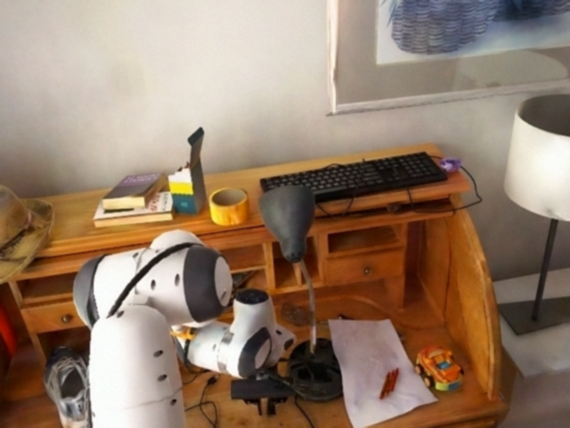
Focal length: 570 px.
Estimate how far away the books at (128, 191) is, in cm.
140.4
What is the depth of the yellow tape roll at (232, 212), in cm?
131.5
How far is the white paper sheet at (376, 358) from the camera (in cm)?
147.0
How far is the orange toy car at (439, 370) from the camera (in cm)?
133.8
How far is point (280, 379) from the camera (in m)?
1.155
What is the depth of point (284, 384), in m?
1.182
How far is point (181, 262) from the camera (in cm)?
74.6
